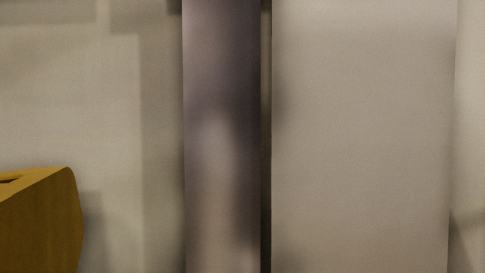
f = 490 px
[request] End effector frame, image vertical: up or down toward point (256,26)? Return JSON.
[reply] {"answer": "up"}
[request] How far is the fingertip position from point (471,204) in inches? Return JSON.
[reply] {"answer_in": 1.5}
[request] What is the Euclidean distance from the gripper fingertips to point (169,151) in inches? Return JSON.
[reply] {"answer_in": 1.0}
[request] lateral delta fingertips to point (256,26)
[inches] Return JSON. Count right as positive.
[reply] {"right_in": -0.3}
